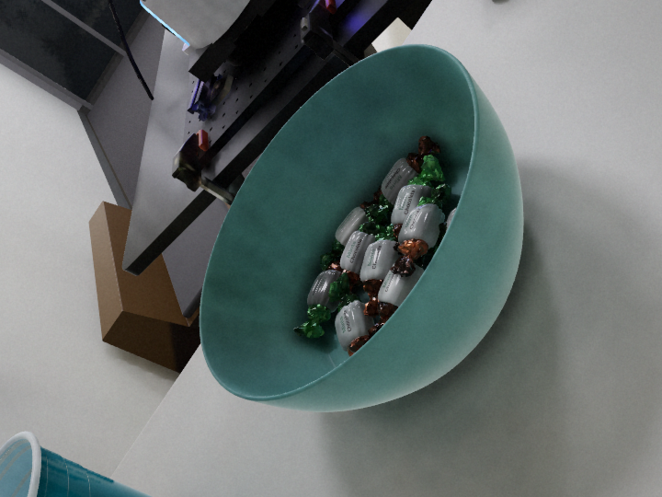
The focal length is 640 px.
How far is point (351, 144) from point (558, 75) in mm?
108

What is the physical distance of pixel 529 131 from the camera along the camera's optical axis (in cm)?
30.4

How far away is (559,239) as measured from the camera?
0.261 m

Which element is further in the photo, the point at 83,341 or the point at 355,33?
the point at 83,341

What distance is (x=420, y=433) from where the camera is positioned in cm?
26.7

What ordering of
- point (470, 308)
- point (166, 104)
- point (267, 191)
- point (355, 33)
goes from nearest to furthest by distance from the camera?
point (470, 308)
point (267, 191)
point (355, 33)
point (166, 104)

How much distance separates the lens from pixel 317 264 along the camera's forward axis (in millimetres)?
360

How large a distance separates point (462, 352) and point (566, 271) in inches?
2.01

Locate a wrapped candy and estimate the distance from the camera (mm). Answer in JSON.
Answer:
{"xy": [350, 329], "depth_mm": 304}

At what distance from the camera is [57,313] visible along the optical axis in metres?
1.841

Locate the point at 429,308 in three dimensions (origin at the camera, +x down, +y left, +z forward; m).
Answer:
(0.020, -0.033, 0.214)

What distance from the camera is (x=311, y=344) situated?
33.2 centimetres

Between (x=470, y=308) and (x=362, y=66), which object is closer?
(x=470, y=308)

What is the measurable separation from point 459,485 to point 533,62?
207 millimetres

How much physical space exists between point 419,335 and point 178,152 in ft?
1.726

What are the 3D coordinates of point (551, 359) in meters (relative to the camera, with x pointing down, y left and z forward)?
(0.041, -0.081, 0.238)

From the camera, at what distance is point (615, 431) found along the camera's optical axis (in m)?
0.209

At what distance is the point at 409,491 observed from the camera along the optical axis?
25.7cm
